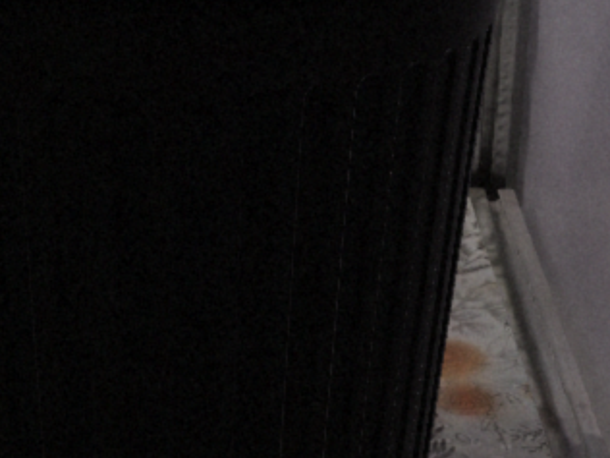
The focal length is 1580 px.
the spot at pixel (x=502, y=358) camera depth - 76.4 centimeters
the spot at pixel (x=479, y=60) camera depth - 46.4 centimeters
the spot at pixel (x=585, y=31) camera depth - 85.4 centimeters
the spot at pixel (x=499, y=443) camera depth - 69.1 centimeters
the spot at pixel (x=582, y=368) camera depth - 85.4 centimeters
